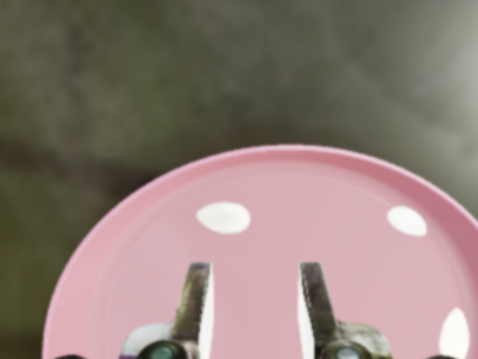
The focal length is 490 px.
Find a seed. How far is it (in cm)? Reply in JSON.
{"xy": [406, 218], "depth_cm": 19.1}
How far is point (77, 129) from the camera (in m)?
0.189
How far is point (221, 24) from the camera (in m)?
0.179
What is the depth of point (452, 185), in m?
0.195
